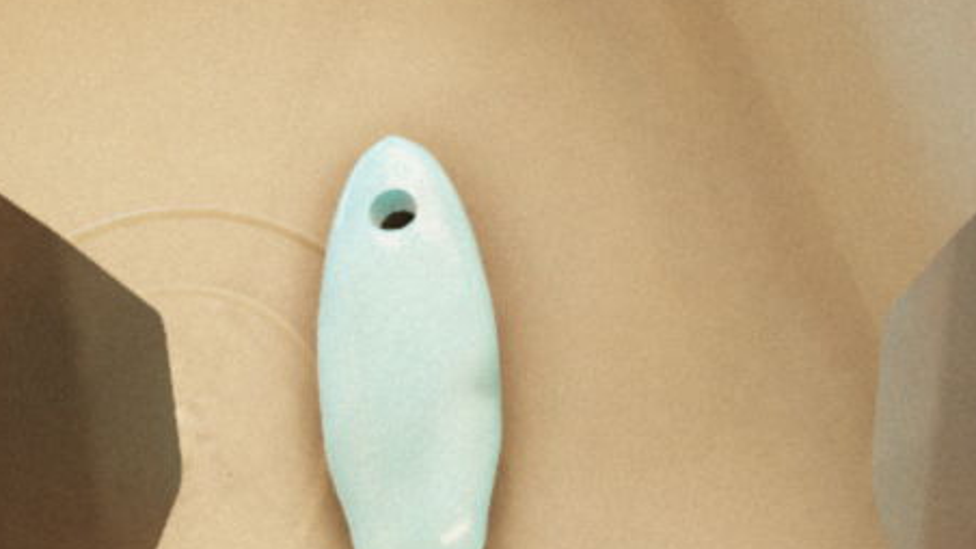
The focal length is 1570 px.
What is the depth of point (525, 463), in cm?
17.4
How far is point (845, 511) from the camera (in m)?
0.168
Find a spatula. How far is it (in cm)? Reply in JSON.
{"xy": [419, 333], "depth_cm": 17.2}
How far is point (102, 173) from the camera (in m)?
0.192
